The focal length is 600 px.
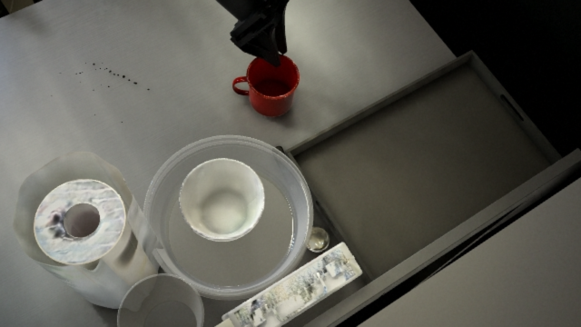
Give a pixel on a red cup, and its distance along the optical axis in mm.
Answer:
[278, 92], 1097 mm

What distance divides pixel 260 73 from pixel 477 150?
1.351 feet

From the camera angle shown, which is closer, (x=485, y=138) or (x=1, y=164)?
(x=1, y=164)

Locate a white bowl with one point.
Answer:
(225, 196)

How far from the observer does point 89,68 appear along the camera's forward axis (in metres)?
1.093

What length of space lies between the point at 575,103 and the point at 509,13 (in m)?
0.196

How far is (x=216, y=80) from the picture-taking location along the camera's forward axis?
1101 mm

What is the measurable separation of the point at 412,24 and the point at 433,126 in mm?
228

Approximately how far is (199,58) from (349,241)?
0.443m

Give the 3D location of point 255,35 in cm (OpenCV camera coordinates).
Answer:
(-5.5, -20.0, 94.0)

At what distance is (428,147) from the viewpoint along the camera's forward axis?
107.0 cm

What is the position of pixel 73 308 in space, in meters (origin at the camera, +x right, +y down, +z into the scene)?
(-0.336, 0.224, 0.927)

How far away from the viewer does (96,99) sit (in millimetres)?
1069

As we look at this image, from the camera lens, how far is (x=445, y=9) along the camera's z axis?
1231 millimetres

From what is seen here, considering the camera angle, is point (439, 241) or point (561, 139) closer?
point (439, 241)

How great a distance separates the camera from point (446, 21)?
1.247 m

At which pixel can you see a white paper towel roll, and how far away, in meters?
(86, 234), 0.787 meters

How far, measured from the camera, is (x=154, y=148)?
3.412 feet

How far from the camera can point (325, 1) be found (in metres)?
1.187

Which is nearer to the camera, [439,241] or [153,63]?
[439,241]
